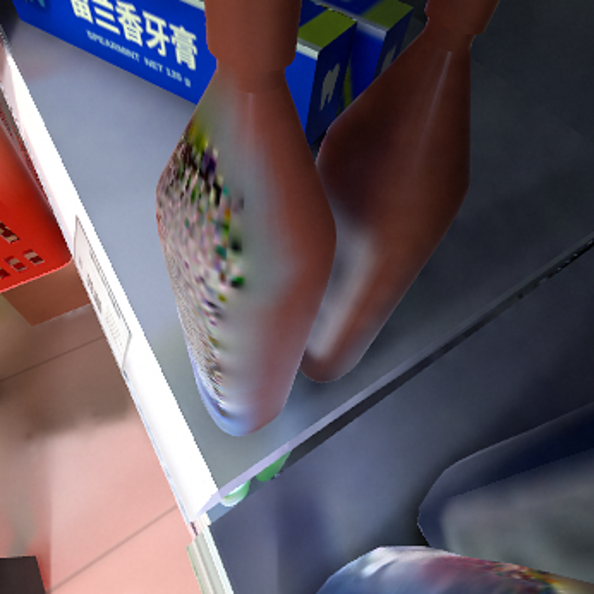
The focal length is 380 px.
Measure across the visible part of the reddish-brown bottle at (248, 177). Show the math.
Physical size: about 2.2 cm
Edges: (156, 185), (317, 172)
Size in the image = sqrt((317 - 156)^2 + (185 - 172)^2) = 162 px
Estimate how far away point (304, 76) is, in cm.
15.9
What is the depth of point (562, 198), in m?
0.207
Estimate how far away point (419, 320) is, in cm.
14.6
